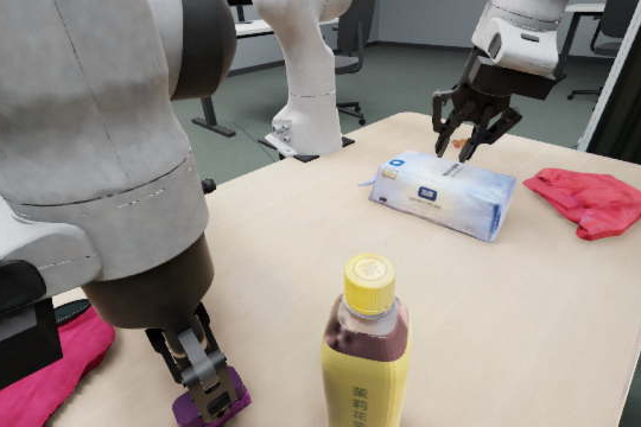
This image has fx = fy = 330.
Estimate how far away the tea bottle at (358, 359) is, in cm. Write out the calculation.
Real span ≈ 5.5 cm
Endpoints: (320, 359), (409, 359)
Apparent span = 409 - 320 = 89 px
Distance = focal length · real span / apparent span = 330 · 5.5 / 89 = 20.4 cm
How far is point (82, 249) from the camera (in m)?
0.153
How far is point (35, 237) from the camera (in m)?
0.143
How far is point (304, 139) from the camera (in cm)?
79.6
